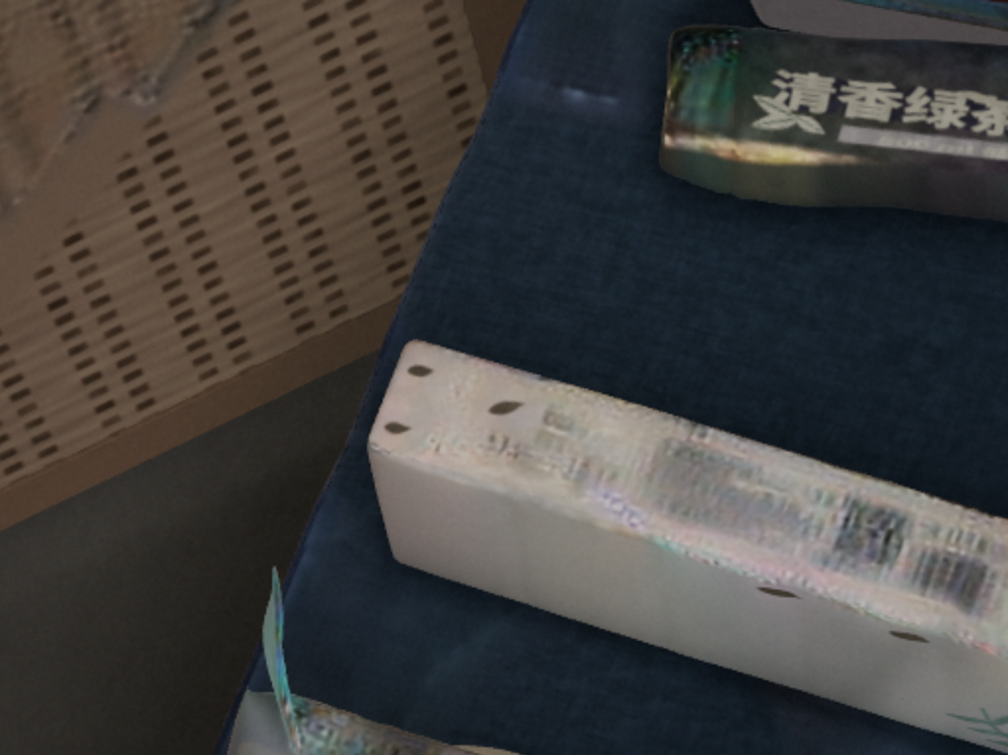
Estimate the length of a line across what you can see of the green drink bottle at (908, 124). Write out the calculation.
Real size ≈ 6.1 cm
Edge pixels: (900, 208), (917, 39)
Size in the image = √((917 - 900)² + (208 - 39)²) = 170 px
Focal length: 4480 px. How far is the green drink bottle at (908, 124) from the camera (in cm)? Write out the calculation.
Depth = focal length × real size / size in the image = 4480 × 6.1 / 170 = 160.8 cm
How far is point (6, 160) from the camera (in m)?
2.246
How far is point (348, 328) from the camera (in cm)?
247.9
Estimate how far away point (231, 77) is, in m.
2.278
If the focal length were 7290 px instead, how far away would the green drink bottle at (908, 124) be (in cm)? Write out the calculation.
Depth = focal length × real size / size in the image = 7290 × 6.1 / 170 = 261.6 cm
